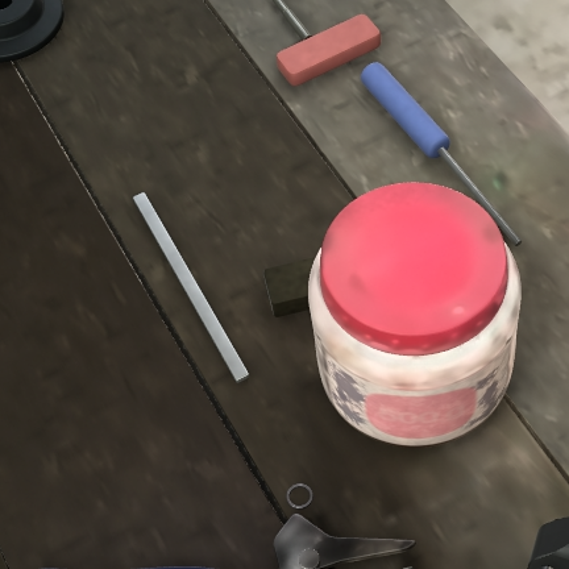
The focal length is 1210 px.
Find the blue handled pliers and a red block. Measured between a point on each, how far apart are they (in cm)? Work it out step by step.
Blue handled pliers: at (308, 548), depth ~ 66.0 cm
Red block: at (319, 61), depth ~ 86.0 cm
Offset in the image plane ~ 30.3 cm
Depth offset = 86.0 - 66.0 = 20.0 cm
Straight-line distance = sqrt(offset in the image plane**2 + depth offset**2) = sqrt(30.3**2 + 20.0**2) = 36.3 cm
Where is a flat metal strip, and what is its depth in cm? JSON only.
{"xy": [219, 339], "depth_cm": 75.0}
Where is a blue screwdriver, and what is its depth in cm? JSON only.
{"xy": [390, 90], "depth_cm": 83.3}
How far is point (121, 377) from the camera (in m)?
0.74
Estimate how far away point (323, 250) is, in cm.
63.9
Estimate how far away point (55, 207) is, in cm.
82.5
